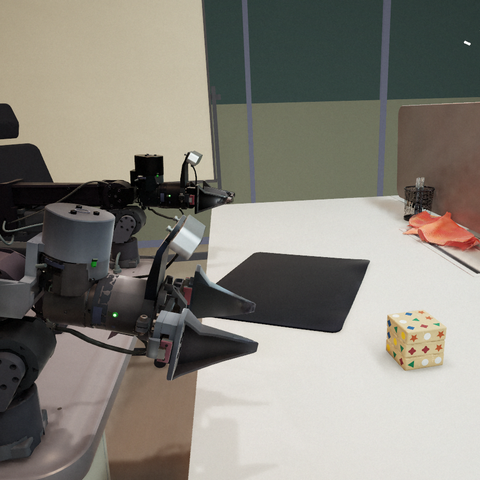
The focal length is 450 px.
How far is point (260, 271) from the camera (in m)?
0.96
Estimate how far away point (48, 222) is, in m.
0.40
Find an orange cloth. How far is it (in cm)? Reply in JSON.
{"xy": [437, 228], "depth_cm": 115.9}
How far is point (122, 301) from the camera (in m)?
0.42
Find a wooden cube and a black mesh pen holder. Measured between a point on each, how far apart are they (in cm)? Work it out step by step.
Wooden cube: pixel (409, 334), depth ≈ 57.3 cm
Black mesh pen holder: pixel (405, 217), depth ≈ 141.2 cm
Difference across the image ≈ 32.1 cm
Depth difference = 141.2 - 57.3 = 83.9 cm
Straight-line distance = sqrt(difference across the image^2 + depth difference^2) = sqrt(32.1^2 + 83.9^2) = 89.8 cm
